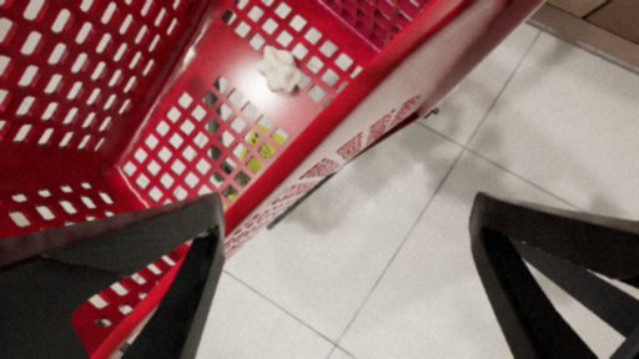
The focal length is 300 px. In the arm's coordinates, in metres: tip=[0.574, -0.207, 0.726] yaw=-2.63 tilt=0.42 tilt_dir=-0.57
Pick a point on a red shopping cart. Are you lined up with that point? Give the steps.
Red shopping cart: at (197, 61)
Where the gripper would land: (378, 159)
Error right in the picture ≈ -0.239 m
Error up in the picture ≈ 0.141 m
Picture right, in the arm's axes = (cos(yaw), sin(yaw)) = (cos(-2.63), sin(-2.63)) = (-0.872, -0.490)
Picture up, in the arm's axes = (-sin(yaw), cos(yaw)) = (0.490, -0.872)
Move = error right * picture right + error up * picture up = -0.239 * (-0.872, -0.490) + 0.141 * (0.490, -0.872) = (0.277, -0.006) m
Goal = tip + move = (0.574, -0.207) + (0.277, -0.006) = (0.851, -0.213) m
Length of the move = sqrt(0.277^2 + (-0.006)^2) = 0.277 m
Lined up (within 0.02 m)? 0.277 >= 0.02, so no
